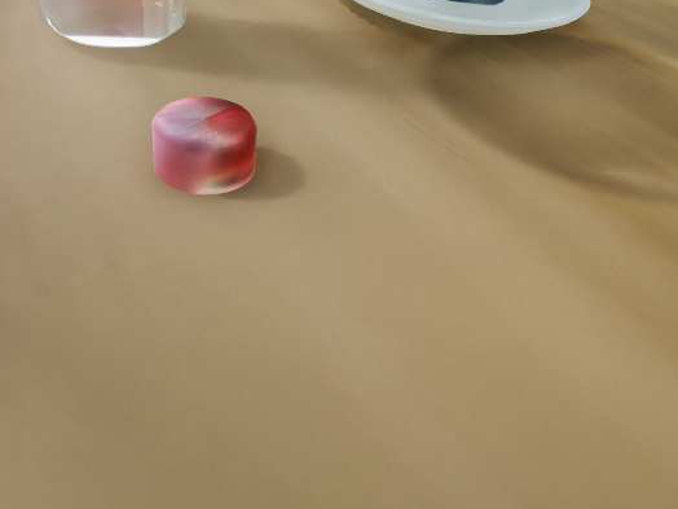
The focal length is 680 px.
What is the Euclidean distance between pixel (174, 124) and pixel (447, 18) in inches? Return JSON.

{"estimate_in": 6.3}

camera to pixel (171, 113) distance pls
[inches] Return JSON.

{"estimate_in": 8.2}

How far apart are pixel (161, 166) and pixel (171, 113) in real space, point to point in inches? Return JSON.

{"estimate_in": 0.7}

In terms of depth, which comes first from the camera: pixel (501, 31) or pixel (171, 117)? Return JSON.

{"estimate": "pixel (171, 117)"}

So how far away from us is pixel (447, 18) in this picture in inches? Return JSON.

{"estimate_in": 12.2}

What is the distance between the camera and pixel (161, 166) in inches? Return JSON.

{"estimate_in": 8.1}

